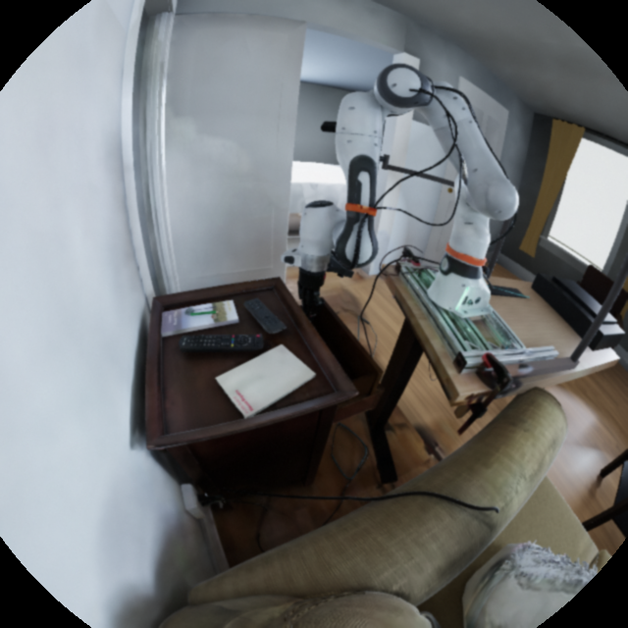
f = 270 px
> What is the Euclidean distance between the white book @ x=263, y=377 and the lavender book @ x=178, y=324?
about 30 centimetres
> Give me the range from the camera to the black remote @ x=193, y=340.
about 60 centimetres
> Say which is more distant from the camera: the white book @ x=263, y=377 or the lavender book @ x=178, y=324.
the lavender book
